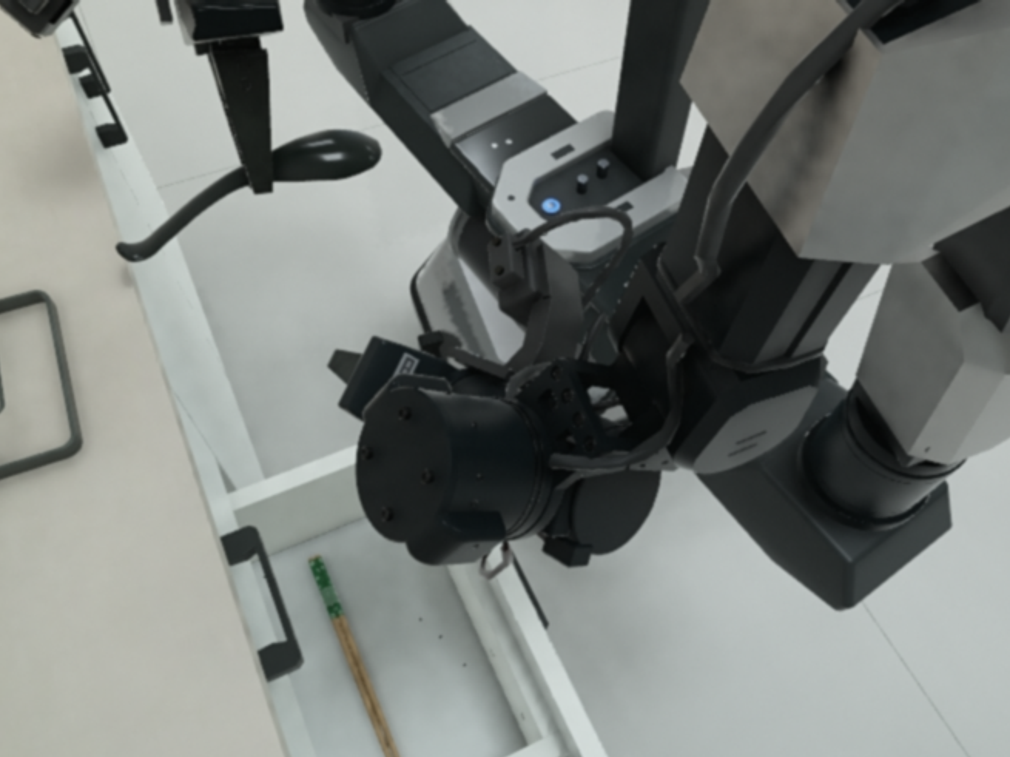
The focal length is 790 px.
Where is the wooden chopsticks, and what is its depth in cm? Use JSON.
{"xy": [327, 600], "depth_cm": 78.4}
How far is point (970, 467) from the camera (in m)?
1.35
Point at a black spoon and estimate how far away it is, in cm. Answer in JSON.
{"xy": [349, 158], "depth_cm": 45.1}
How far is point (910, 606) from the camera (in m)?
1.23
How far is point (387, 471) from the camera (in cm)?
29.5
